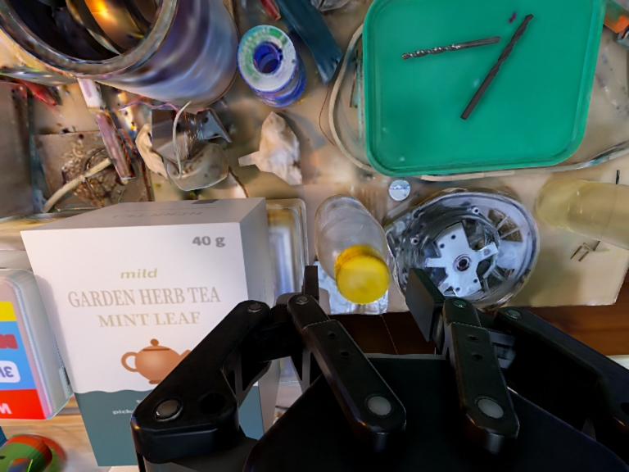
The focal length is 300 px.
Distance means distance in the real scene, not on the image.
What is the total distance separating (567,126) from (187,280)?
0.29 metres

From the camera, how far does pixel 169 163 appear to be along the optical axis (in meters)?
0.25

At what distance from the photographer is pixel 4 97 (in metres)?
0.26

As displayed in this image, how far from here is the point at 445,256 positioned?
265 mm

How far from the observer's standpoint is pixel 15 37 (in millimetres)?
149

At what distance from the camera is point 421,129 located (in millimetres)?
232

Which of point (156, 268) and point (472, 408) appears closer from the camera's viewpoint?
point (472, 408)

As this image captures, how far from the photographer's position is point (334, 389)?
7.5cm

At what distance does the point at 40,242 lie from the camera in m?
0.14

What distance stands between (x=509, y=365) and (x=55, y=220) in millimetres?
280

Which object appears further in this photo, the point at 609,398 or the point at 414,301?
the point at 414,301

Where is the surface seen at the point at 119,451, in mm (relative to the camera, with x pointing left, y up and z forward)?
(119, -131, 180)

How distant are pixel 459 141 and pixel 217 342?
23.0 cm

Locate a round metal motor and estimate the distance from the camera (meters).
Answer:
(466, 263), 0.271 meters

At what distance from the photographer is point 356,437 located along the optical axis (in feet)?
0.21

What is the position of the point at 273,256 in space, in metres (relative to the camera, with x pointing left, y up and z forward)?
(0.031, -0.015, 0.227)

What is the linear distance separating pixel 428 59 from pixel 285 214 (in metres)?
0.15

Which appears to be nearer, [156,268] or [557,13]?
[156,268]
